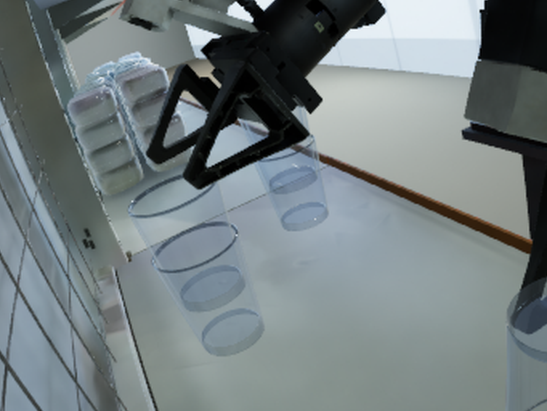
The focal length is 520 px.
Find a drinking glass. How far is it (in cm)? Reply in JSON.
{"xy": [178, 217], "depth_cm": 32.2}
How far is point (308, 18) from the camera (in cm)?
35.2
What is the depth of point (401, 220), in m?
0.502
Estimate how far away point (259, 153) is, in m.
0.321
